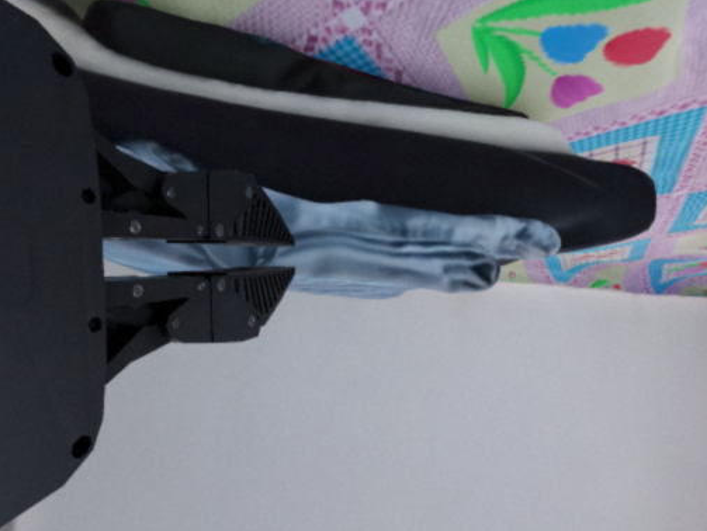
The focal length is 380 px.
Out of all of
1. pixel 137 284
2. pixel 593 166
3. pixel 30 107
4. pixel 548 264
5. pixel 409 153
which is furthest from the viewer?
pixel 548 264

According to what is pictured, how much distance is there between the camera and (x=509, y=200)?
27.2 cm

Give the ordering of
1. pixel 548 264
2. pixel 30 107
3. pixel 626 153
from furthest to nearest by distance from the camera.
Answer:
pixel 548 264 → pixel 626 153 → pixel 30 107

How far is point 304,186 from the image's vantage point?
0.820ft

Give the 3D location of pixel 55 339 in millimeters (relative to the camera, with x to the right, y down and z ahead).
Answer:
(-50, 13, 72)

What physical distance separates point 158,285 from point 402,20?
0.807 ft

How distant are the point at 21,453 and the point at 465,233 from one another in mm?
235

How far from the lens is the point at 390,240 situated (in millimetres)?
234

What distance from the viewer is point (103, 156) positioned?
0.344 ft

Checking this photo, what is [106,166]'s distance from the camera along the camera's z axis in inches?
4.25

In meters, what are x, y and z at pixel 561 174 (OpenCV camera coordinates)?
(0.163, -0.070, 0.273)

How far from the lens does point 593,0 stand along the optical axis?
0.231 metres

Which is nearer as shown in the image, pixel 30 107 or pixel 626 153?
pixel 30 107

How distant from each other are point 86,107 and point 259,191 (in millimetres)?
97

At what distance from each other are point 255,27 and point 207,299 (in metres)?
0.232

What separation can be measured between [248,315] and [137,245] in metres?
0.074

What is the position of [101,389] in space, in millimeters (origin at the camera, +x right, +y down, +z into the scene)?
(-48, 25, 81)

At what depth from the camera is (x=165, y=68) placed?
0.276 metres

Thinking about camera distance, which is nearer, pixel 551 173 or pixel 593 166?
pixel 551 173

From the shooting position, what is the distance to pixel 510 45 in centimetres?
27.3

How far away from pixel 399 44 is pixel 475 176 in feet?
0.373

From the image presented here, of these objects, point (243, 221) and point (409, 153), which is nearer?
point (243, 221)

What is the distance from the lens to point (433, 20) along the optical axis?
0.260m
